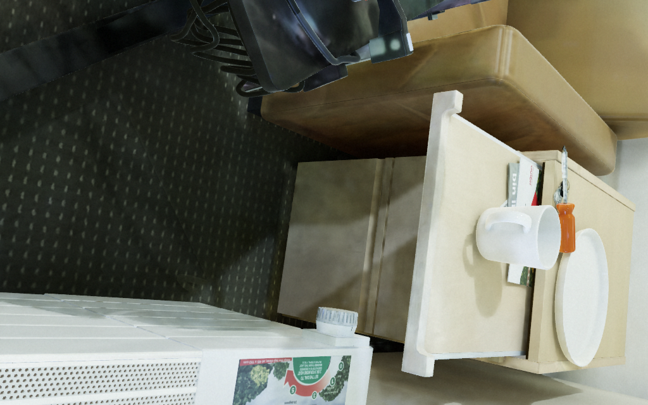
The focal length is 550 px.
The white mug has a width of 86 mm.
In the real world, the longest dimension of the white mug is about 128 mm.
